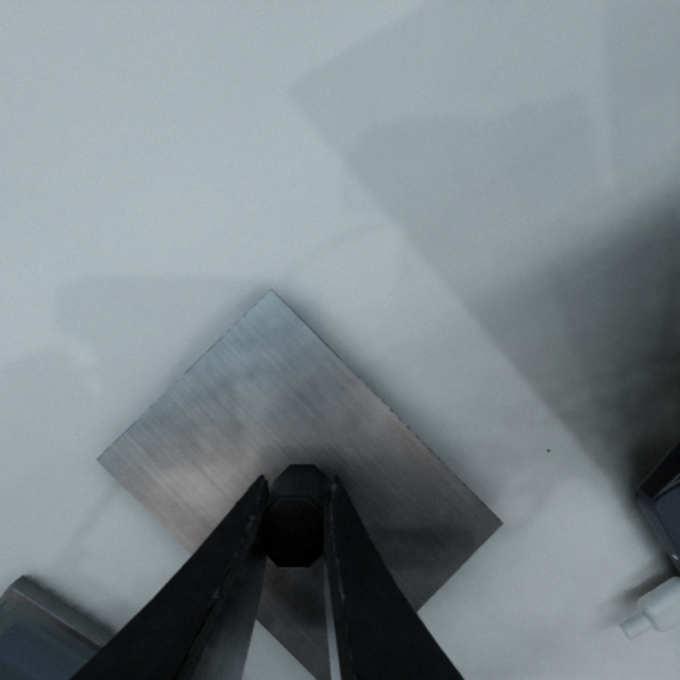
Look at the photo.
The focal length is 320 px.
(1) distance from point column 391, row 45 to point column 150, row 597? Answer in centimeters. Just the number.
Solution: 23.5
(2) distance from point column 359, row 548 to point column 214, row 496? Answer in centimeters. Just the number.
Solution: 6.0
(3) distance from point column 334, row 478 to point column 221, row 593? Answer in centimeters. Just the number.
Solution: 4.3
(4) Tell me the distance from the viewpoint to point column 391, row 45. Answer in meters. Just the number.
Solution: 0.123
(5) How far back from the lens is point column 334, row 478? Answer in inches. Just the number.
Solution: 3.9
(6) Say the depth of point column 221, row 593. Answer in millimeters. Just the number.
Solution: 63
